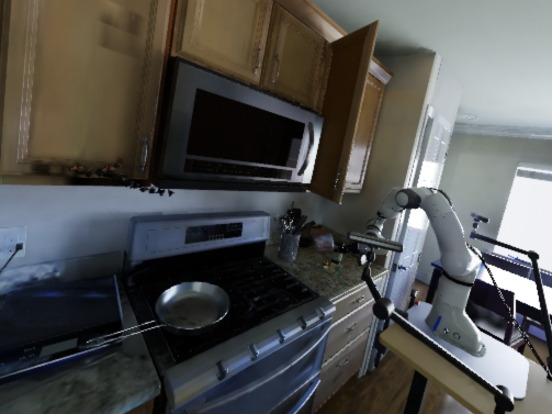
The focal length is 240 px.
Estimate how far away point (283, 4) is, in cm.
108.9
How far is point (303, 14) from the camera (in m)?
1.163
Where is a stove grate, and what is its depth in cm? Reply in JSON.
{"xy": [236, 321], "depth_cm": 94.4}
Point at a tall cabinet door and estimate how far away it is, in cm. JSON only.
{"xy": [100, 118], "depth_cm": 73.3}
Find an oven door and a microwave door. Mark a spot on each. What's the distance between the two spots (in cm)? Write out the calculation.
Oven door: at (297, 357), depth ~ 91.5 cm
Microwave door: at (232, 130), depth ~ 94.1 cm
Offset across the image ~ 89.8 cm
Depth offset = 94.1 - 91.5 = 2.6 cm
Total distance = sqrt(offset across the image**2 + depth offset**2) = sqrt(89.8**2 + 2.6**2) = 89.8 cm
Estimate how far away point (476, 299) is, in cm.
190.1
